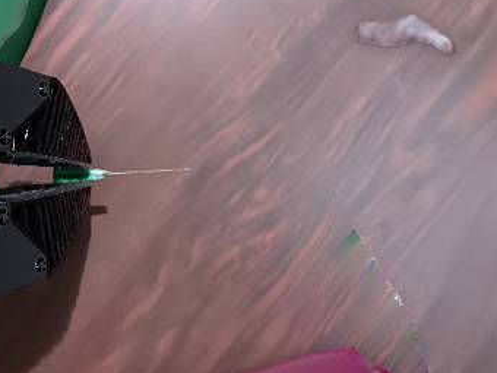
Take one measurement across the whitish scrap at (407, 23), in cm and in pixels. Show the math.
True size ≈ 1.9 cm
Opposite edges: (404, 46), (409, 11)
Apparent size = √((409 - 404)² + (46 - 11)²) = 35 px
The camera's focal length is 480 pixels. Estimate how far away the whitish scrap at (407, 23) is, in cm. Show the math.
Distance from the camera = focal length × true size / apparent size = 480 × 1.9 / 35 = 26.1 cm
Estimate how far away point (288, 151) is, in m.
0.252
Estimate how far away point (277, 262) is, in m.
0.252
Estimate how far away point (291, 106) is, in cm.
25.2
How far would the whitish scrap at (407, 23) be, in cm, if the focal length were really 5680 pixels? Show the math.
Distance from the camera = focal length × true size / apparent size = 5680 × 1.9 / 35 = 308.3 cm
